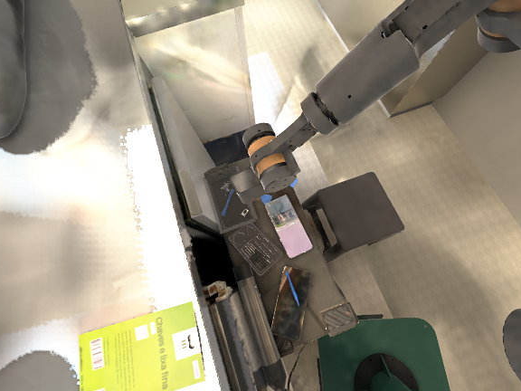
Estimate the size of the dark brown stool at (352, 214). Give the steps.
Physical span ≈ 38.3 cm
Edges: (317, 230), (388, 199)
Apparent span = √((388 − 317)² + (230 − 199)²) = 77 px
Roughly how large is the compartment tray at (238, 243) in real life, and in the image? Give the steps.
Physical span ≈ 13.7 cm
Edges: (237, 230), (272, 265)
Apparent span = √((272 − 237)² + (265 − 230)²) = 49 px
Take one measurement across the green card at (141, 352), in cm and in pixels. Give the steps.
Physical span ≈ 19.4 cm
Edges: (79, 363), (199, 343)
Apparent span = √((199 − 79)² + (363 − 343)²) = 122 px
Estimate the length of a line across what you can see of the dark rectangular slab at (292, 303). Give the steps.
Physical span ≈ 7.6 cm
Edges: (276, 300), (306, 306)
Apparent span = √((306 − 276)² + (306 − 300)²) = 31 px
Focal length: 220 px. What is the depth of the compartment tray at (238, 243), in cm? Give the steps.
Depth = focal length × physical span ÷ apparent span = 220 × 13.7 ÷ 49 = 61.5 cm
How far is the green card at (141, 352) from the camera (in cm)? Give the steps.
Depth = focal length × physical span ÷ apparent span = 220 × 19.4 ÷ 122 = 35.0 cm
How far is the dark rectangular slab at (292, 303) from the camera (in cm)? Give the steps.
Depth = focal length × physical span ÷ apparent span = 220 × 7.6 ÷ 31 = 53.9 cm
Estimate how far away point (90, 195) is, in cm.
42.5
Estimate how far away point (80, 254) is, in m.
0.394
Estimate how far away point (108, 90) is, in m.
0.497
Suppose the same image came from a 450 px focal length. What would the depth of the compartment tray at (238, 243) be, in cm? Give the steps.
Depth = focal length × physical span ÷ apparent span = 450 × 13.7 ÷ 49 = 125.8 cm
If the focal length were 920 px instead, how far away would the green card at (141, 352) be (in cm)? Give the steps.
Depth = focal length × physical span ÷ apparent span = 920 × 19.4 ÷ 122 = 146.3 cm
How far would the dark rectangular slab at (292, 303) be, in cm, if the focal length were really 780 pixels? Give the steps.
Depth = focal length × physical span ÷ apparent span = 780 × 7.6 ÷ 31 = 191.2 cm
